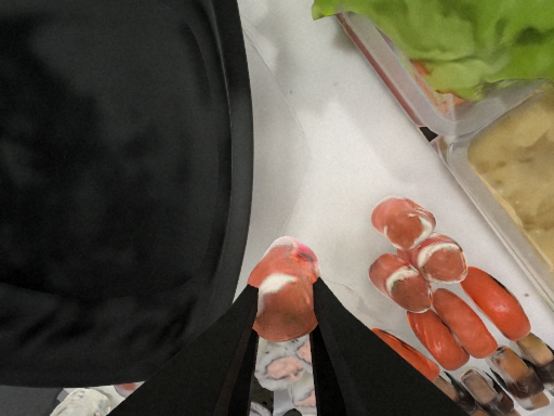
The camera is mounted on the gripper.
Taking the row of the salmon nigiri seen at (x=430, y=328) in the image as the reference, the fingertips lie above it.
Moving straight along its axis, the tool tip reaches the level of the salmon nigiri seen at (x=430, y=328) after 4.3 cm.
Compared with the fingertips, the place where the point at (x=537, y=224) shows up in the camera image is higher.
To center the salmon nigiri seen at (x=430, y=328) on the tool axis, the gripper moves 11.5 cm right and 8.6 cm down.
